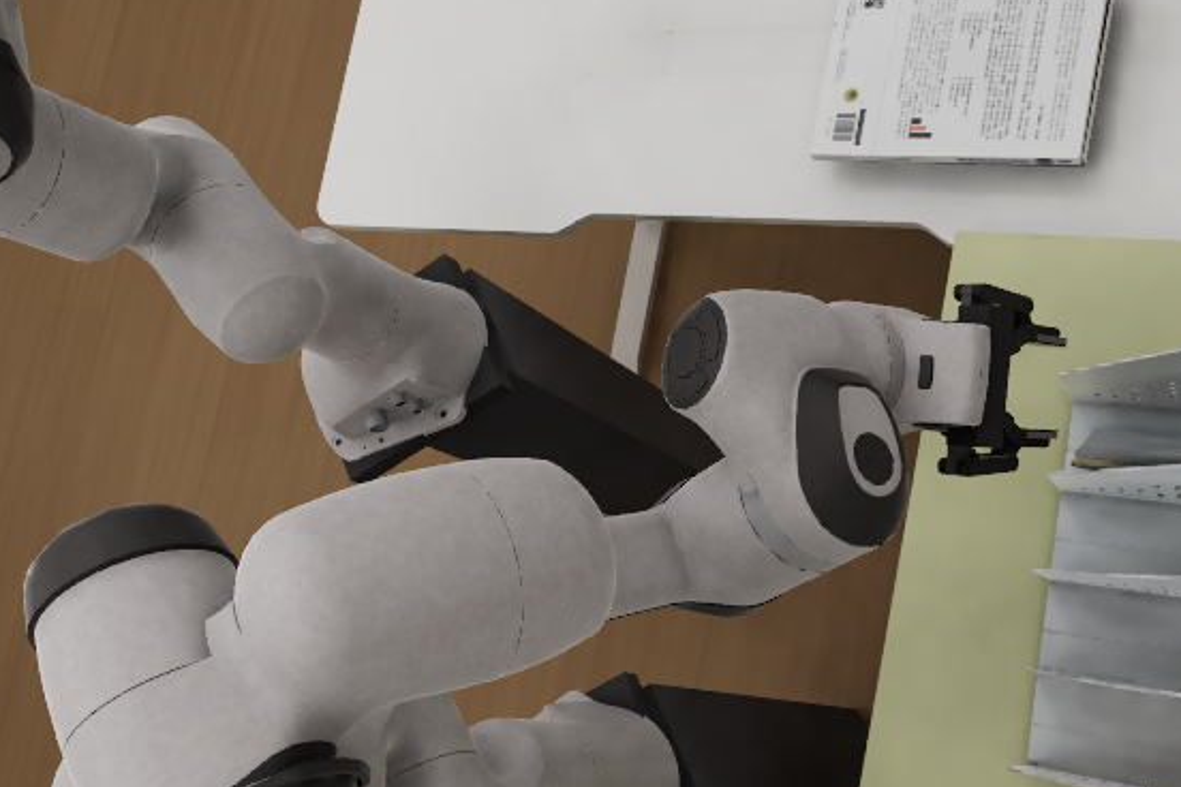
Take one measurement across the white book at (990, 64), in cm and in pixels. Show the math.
Physical size ≈ 25.5 cm
Edges: (826, 62), (1095, 66)
Size in pixels = √((1095 − 826)² + (66 − 62)²) = 269 px
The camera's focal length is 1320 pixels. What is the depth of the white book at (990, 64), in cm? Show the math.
Depth = focal length × physical size / size in pixels = 1320 × 25.5 / 269 = 125.1 cm
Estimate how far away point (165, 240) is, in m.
1.065
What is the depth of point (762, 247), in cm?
214.6
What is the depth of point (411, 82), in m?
1.596
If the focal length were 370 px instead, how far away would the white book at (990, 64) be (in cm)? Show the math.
Depth = focal length × physical size / size in pixels = 370 × 25.5 / 269 = 35.1 cm
